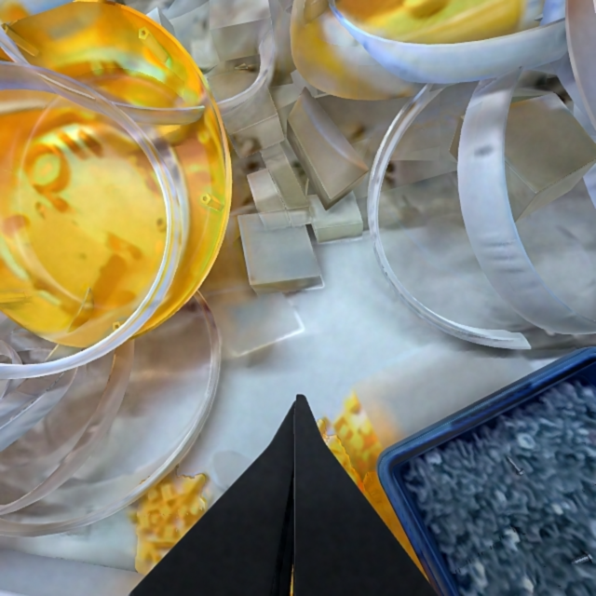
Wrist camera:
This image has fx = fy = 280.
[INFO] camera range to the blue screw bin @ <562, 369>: 127 mm
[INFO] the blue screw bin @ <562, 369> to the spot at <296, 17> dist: 260 mm
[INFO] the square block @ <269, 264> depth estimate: 225 mm
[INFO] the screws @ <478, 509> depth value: 128 mm
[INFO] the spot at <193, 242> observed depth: 188 mm
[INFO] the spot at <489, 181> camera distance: 131 mm
